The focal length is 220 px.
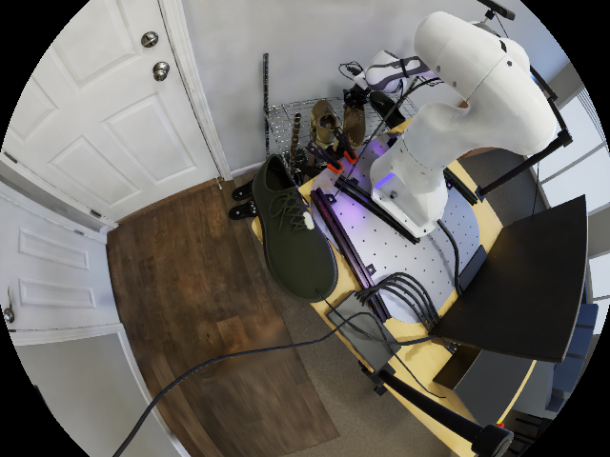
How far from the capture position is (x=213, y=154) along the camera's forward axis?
111.3 centimetres

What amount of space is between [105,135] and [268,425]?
1856 mm

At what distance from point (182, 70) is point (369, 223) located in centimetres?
83.5

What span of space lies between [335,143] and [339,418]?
1590mm

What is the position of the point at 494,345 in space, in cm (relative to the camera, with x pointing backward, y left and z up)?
(-23.5, -33.1, -20.4)

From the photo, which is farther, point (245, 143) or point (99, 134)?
point (245, 143)

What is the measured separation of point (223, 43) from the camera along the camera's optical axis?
0.54 m

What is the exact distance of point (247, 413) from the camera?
1000 millimetres

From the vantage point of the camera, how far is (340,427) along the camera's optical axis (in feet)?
3.35

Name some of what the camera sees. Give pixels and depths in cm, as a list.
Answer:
- monitor (521, 298): 25.8 cm
- dark green shoe (286, 224): 39.7 cm
- wire shelf (296, 128): 59.1 cm

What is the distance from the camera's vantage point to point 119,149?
28.22 inches

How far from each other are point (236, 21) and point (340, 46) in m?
0.48

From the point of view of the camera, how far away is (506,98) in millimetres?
145

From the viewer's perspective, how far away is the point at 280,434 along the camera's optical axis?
3.188 ft

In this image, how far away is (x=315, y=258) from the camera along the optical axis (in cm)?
40.0

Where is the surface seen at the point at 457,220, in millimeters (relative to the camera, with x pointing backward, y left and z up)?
(-531, -454, 24)

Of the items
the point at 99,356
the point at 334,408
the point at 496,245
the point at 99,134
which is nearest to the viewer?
the point at 496,245

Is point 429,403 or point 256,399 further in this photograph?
point 256,399
